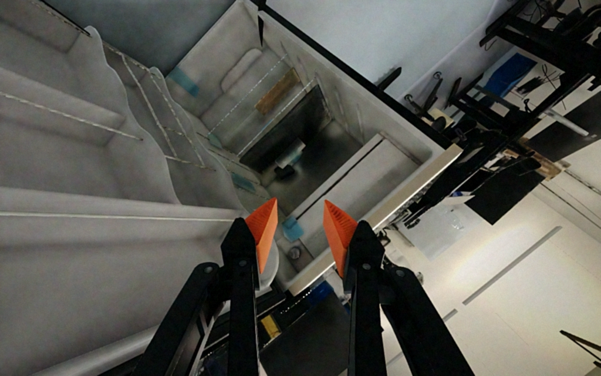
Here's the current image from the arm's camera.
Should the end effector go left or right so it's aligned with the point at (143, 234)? Left.
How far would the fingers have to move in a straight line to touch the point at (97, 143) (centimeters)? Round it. 42 centimeters.
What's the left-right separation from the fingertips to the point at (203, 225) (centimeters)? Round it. Left: 17 centimeters.
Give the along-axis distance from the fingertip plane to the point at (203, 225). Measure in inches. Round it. 6 inches.
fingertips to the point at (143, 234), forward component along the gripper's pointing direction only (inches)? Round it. 3 inches.
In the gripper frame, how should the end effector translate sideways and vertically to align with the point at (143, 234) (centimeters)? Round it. Left: 22 centimeters, then down: 9 centimeters.
